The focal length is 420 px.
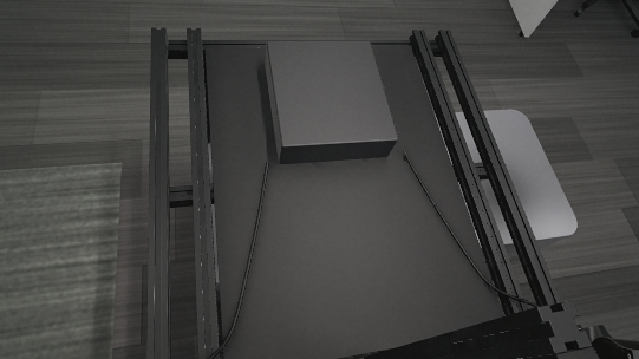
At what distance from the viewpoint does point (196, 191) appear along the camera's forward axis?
0.738 m

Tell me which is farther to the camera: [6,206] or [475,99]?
[6,206]

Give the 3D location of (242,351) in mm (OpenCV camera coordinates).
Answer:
(-120, 268, 659)

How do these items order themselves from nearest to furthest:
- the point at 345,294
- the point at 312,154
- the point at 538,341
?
the point at 538,341, the point at 345,294, the point at 312,154

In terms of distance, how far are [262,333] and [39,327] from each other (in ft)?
3.250

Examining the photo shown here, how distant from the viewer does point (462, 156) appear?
868mm

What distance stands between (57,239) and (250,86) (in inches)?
38.43

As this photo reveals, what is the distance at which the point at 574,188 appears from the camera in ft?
6.085

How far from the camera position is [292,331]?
0.684 m

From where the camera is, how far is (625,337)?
1.572 meters

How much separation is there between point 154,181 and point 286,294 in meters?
0.304

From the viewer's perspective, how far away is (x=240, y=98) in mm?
871

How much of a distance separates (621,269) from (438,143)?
134.7 cm

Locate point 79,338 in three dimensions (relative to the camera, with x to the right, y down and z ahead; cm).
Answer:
(-72.9, 48.2, 128.7)

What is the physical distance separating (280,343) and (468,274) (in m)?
0.366

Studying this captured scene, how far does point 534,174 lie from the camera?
4.650 ft

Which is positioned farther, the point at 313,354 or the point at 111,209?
the point at 111,209

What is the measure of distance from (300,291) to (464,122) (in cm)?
101.7

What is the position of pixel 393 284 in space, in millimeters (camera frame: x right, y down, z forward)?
(133, 186, 746)

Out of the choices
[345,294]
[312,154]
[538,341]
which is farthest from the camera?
[312,154]

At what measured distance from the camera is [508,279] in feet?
2.512

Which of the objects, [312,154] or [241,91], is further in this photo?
[241,91]

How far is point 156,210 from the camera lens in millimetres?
717
